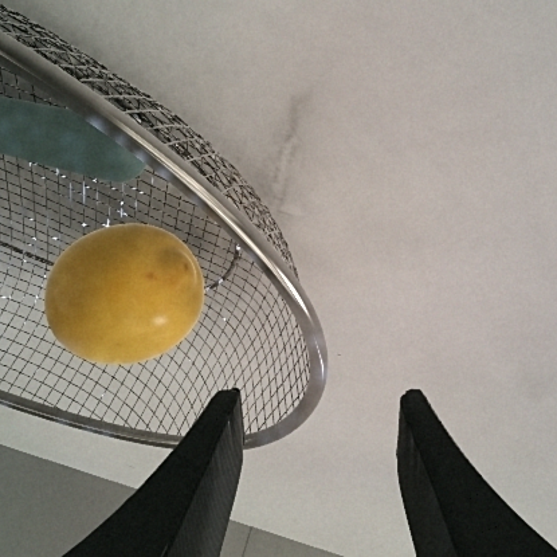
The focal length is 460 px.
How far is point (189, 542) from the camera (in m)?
0.089
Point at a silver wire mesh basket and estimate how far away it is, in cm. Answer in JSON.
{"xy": [155, 153], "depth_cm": 10.5}
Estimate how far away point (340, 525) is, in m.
0.459
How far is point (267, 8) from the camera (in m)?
0.144
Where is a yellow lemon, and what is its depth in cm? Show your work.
Pixel: (97, 305)
Opposite edges: (124, 224), (124, 363)
Size in the image = 363 - 224 = 139 px
Actual size ≈ 5.4 cm
Depth = focal length * actual size / size in the image = 460 * 5.4 / 139 = 17.9 cm
